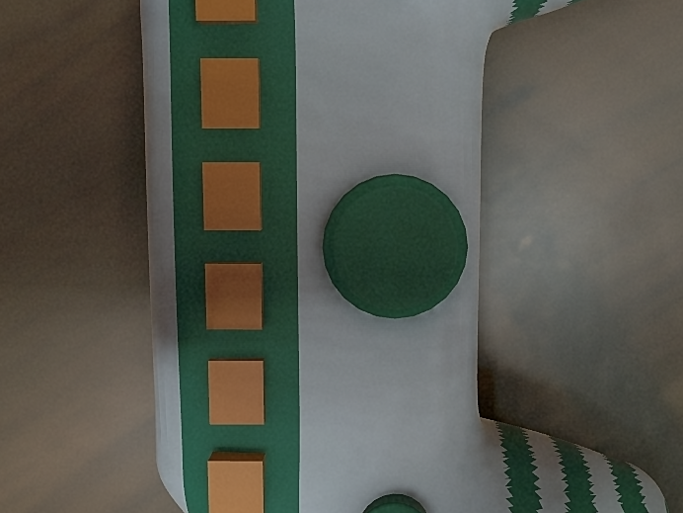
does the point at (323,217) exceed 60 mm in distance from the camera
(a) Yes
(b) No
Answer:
a
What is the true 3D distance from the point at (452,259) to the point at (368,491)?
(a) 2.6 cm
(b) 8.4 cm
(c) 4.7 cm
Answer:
c
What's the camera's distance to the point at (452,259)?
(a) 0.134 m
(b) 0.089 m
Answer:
a
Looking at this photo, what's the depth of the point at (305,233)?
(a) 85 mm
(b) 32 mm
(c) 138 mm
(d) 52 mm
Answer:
c
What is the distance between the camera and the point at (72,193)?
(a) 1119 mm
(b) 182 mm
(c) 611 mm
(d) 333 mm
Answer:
b
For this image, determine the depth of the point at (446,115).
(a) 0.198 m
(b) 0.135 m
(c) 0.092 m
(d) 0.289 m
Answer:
b
